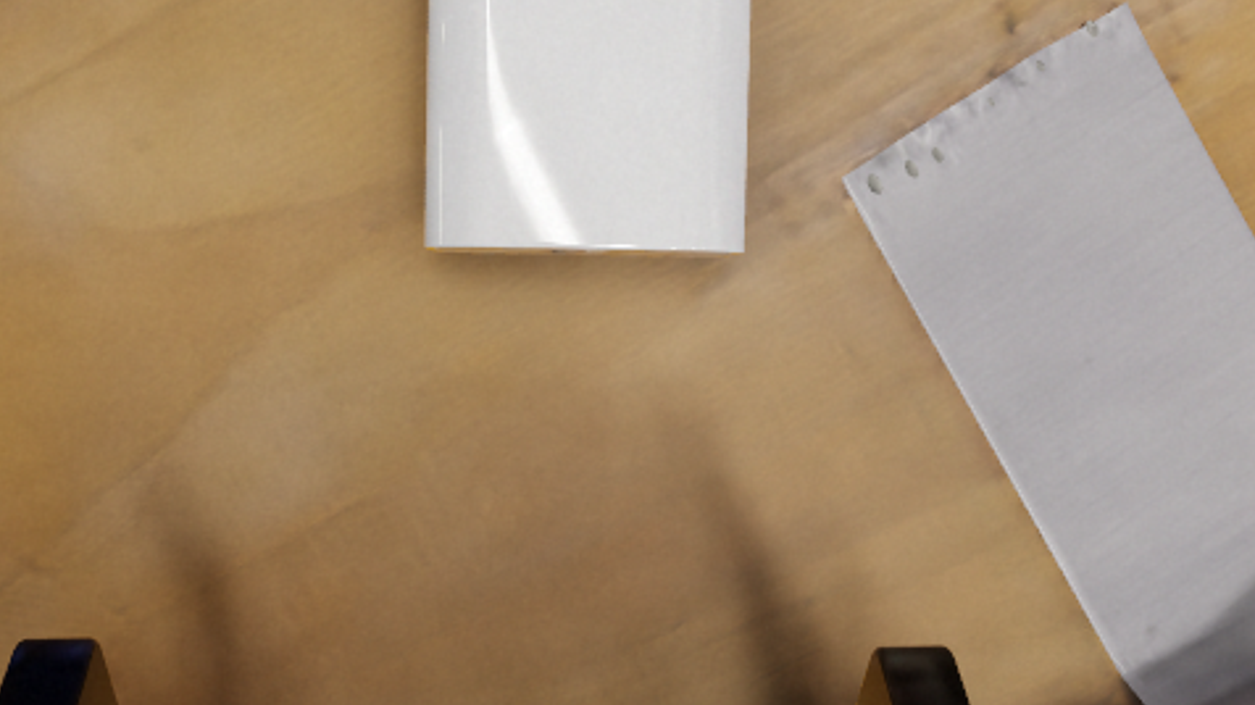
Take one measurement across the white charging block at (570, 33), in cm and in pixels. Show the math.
Physical size ≈ 4.0 cm
Opposite edges: (428, 30), (749, 37)
Size in pixels = √((749 - 428)² + (37 - 30)²) = 321 px
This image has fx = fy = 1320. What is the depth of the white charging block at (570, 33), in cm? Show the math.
Distance = focal length · physical size / size in pixels = 1320 · 4.0 / 321 = 16.4 cm
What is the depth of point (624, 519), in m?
0.19
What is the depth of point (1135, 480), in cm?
19.1
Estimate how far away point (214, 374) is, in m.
0.19
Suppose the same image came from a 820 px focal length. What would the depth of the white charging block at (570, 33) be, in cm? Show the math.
Distance = focal length · physical size / size in pixels = 820 · 4.0 / 321 = 10.2 cm
